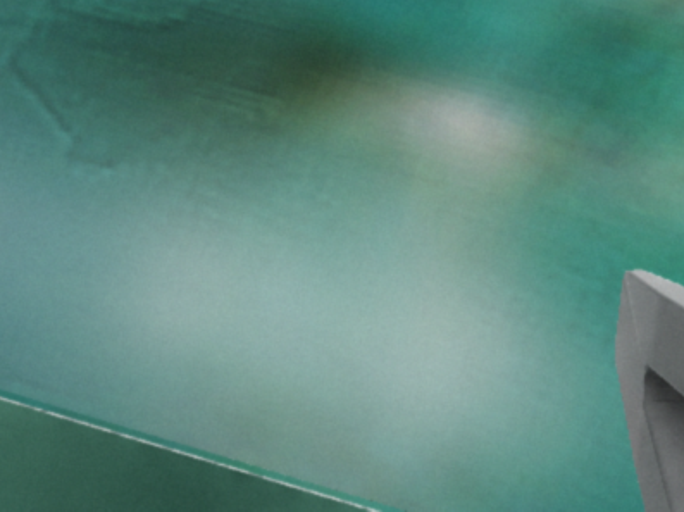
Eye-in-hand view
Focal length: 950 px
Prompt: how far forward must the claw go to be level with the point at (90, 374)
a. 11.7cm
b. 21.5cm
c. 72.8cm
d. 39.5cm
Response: a. 11.7cm

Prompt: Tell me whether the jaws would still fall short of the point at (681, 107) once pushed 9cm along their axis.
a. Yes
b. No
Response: a. Yes

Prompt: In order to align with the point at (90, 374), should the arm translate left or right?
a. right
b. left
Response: b. left

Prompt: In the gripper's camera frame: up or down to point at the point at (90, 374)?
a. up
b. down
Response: b. down

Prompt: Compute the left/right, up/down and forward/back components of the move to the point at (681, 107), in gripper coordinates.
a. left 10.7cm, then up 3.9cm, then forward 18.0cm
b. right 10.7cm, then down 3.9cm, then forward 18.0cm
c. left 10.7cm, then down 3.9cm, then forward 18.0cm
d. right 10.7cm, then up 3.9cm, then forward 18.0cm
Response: b. right 10.7cm, then down 3.9cm, then forward 18.0cm

